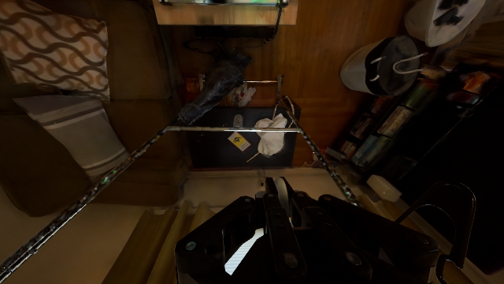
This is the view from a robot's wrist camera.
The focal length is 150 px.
Relative to the jaws and in their own frame, the black clothes hanger at pixel (457,204) is 25.7 cm right, 4.6 cm down and 3.0 cm forward.
